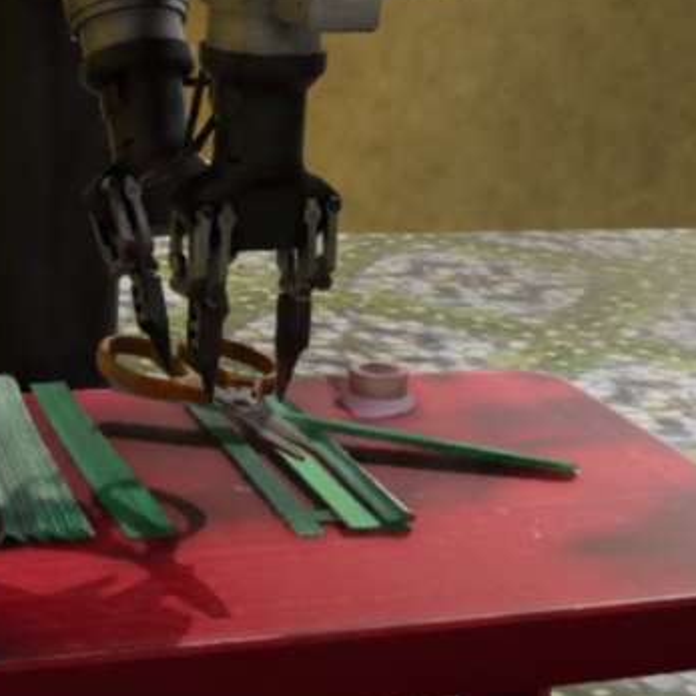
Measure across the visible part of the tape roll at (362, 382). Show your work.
Physical size ≈ 4.1 cm
Edge pixels: (349, 381), (409, 381)
Size in the image = 409 - 349 = 60 px
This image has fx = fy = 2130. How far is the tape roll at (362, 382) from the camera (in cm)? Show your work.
Distance = focal length * physical size / size in the image = 2130 * 4.1 / 60 = 145.6 cm
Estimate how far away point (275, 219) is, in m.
1.154
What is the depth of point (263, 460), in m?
1.327
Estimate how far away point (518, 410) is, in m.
1.465
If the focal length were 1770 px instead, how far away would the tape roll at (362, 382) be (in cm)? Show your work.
Distance = focal length * physical size / size in the image = 1770 * 4.1 / 60 = 120.9 cm
